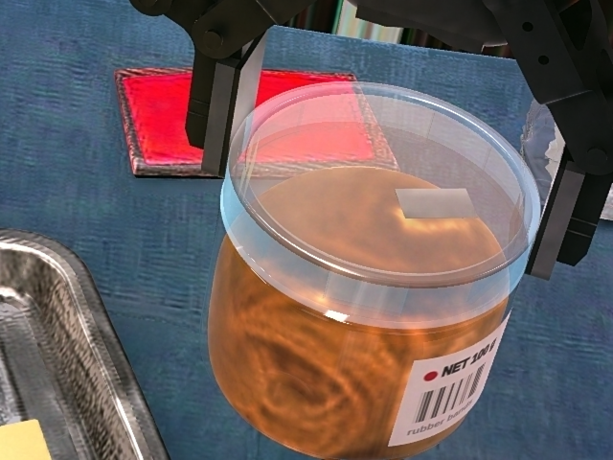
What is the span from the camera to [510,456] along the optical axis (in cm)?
56.1

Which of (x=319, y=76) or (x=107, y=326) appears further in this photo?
(x=319, y=76)

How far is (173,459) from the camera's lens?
53.3 centimetres

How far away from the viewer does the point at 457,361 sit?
376mm

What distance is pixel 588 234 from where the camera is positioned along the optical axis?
36.8 cm

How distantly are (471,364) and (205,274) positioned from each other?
0.246 meters

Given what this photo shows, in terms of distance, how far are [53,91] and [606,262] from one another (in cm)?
27.1

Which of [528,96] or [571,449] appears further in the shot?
[528,96]

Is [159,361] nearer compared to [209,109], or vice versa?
[209,109]

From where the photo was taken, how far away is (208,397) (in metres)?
0.559

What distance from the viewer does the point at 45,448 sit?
0.435 metres

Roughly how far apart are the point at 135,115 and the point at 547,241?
34.6 cm

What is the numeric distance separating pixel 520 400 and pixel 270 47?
257 mm

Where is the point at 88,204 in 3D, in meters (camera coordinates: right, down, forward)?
(-0.095, -0.011, 0.635)

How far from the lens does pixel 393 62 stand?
0.763 metres

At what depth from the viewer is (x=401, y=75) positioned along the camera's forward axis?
75.5cm

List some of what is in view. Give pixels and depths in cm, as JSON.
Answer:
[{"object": "clear plastic jar", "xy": [270, 380], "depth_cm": 38.1}]

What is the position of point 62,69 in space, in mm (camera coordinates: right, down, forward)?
(-119, -78, 710)
